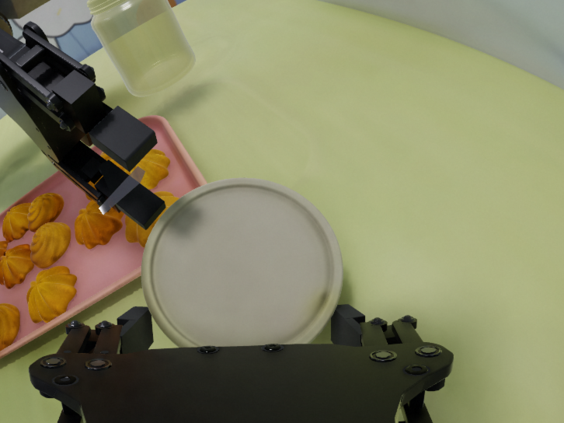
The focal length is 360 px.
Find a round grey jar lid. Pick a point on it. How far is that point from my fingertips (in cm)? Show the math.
Where the fingertips would meet: pixel (241, 328), depth ~ 13.2 cm
Round grey jar lid: pixel (240, 233), depth ~ 14.3 cm
Ahead = object depth - fingertip depth = 14.3 - 13.2 = 1.1 cm
Right of the fingertips ~ 0.0 cm
Down from the fingertips ~ -3.6 cm
Total distance = sqrt(ahead**2 + right**2 + down**2) = sqrt(1.1**2 + 0.0**2 + (-3.6)**2) = 3.8 cm
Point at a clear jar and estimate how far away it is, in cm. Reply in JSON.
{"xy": [130, 12], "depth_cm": 31.0}
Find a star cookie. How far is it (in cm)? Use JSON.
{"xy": [12, 271], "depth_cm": 23.5}
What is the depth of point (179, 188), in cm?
24.7
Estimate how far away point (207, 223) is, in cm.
14.5
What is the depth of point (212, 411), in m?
0.049
